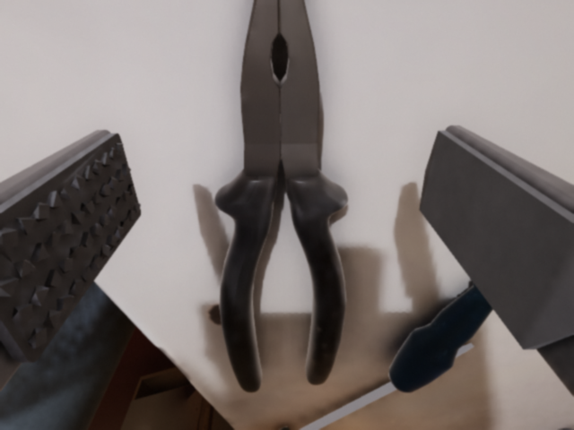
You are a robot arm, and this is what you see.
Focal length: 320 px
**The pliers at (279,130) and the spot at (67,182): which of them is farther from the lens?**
pliers at (279,130)

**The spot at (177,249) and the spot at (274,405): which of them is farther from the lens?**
spot at (274,405)

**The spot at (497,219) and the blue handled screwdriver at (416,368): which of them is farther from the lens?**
blue handled screwdriver at (416,368)

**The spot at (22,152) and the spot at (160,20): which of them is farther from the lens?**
spot at (22,152)

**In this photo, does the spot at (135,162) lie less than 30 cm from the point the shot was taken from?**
yep

